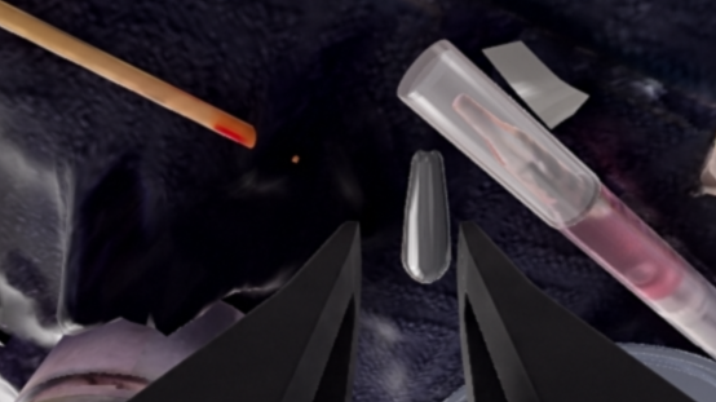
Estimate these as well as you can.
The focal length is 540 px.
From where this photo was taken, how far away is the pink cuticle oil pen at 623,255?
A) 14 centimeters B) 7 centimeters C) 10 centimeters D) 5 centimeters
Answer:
C
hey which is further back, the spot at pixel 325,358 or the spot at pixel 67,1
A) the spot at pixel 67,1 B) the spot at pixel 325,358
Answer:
A
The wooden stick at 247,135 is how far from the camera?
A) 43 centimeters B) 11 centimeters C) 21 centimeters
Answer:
B
